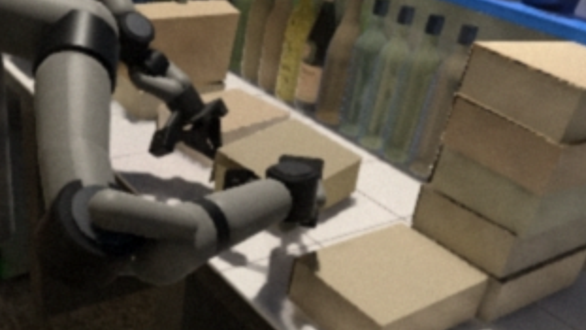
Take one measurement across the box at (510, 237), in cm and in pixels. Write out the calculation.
Real span ≈ 24.1 cm
Edges: (410, 221), (574, 248)
Span in the image = √((574 − 410)² + (248 − 221)²) = 166 px
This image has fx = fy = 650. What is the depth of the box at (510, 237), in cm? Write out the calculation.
Depth = focal length × real span / span in the image = 650 × 24.1 / 166 = 94.4 cm
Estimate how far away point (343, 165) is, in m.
1.124
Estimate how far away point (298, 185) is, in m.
0.744
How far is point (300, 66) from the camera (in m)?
1.528
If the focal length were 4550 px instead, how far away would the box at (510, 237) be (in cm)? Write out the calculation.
Depth = focal length × real span / span in the image = 4550 × 24.1 / 166 = 660.6 cm
